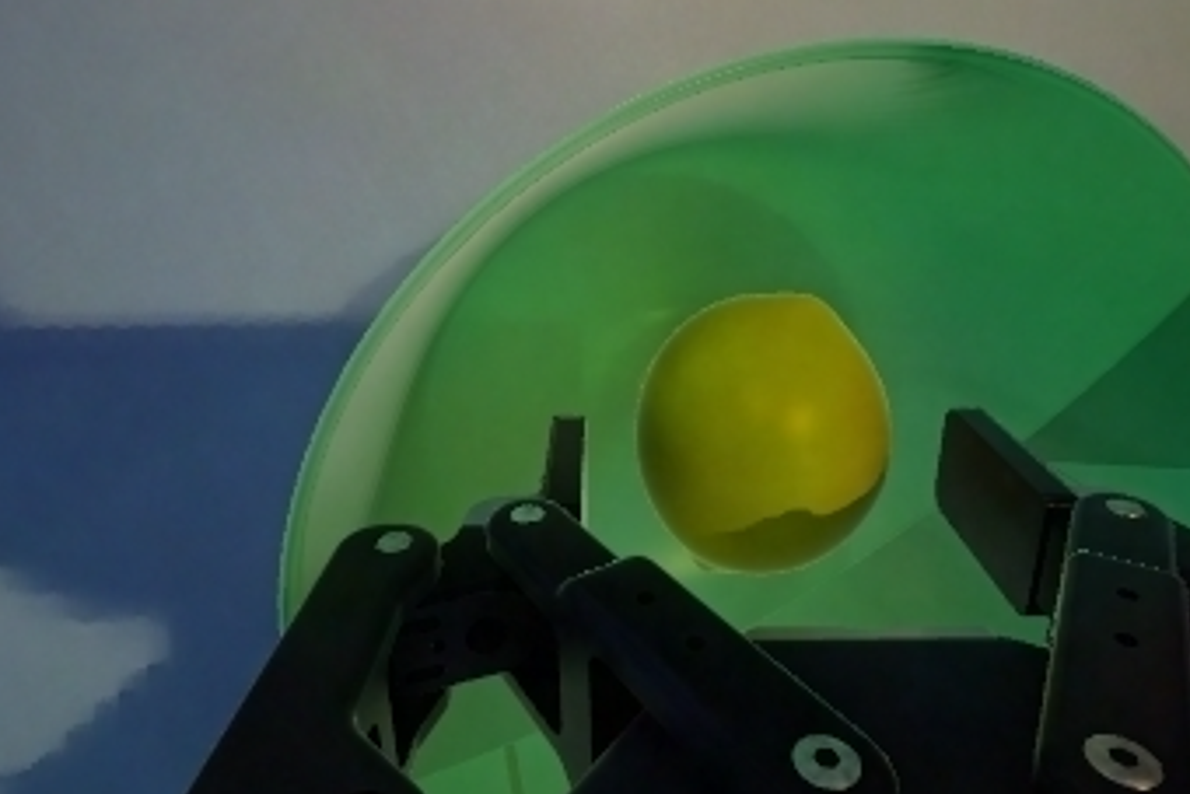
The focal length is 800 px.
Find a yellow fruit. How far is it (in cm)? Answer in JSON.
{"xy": [782, 452], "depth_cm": 14.8}
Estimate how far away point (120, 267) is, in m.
0.159
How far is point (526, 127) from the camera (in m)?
0.168
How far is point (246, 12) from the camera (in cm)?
14.9
